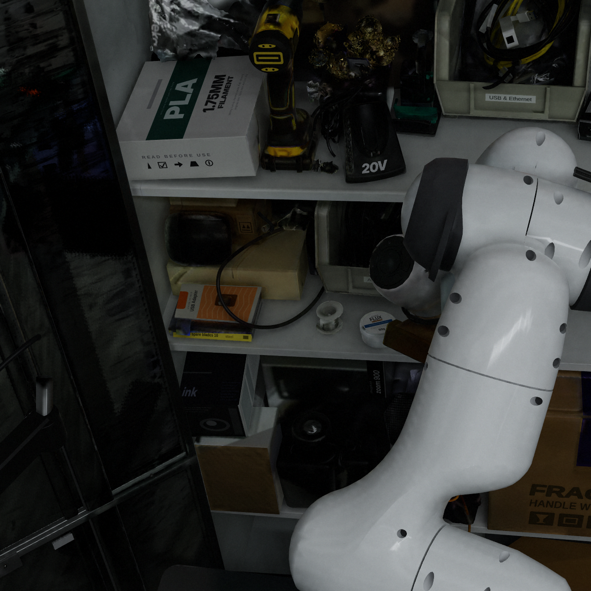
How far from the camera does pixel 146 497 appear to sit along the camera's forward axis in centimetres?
197.7

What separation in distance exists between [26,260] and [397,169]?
20.47 inches

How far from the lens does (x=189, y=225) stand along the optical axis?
1.85m

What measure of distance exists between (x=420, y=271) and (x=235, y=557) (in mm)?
1252

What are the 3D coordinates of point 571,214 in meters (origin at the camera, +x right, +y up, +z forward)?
(0.243, 0.071, 1.011)

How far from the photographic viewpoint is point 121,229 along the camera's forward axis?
162.7 centimetres

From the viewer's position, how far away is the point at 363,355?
1.79 meters

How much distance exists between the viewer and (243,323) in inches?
70.91

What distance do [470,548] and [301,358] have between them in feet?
3.31

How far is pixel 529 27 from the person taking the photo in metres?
1.63

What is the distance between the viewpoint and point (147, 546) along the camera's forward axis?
2051 mm

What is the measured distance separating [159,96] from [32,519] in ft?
2.34

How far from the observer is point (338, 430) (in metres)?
2.03

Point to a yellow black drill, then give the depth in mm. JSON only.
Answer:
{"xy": [280, 29], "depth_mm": 1473}

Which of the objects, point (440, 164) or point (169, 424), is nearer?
point (440, 164)

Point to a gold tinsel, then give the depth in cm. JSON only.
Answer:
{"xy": [331, 41], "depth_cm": 160.1}

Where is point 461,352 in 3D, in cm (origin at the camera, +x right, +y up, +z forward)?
(13.6, -4.7, 94.3)

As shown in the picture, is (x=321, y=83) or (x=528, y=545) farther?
(x=528, y=545)

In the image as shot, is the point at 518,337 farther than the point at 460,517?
No
